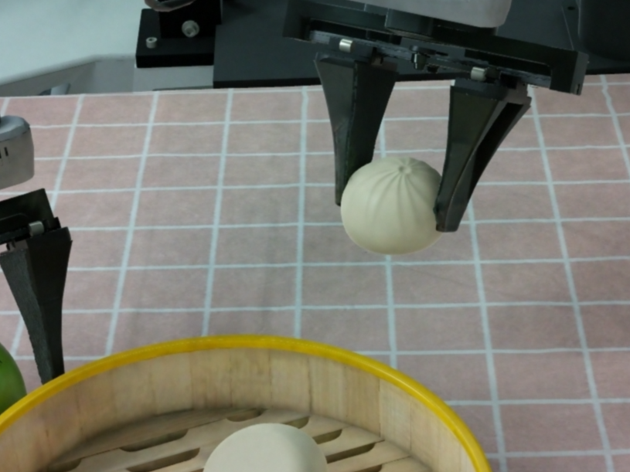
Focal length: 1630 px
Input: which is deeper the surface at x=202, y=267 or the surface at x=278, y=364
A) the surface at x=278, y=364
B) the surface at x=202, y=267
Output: B) the surface at x=202, y=267
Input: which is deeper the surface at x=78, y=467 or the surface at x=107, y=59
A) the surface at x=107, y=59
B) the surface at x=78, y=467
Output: A) the surface at x=107, y=59
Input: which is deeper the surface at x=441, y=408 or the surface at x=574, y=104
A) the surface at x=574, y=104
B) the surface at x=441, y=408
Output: A) the surface at x=574, y=104
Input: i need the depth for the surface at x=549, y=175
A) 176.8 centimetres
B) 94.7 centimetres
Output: B) 94.7 centimetres
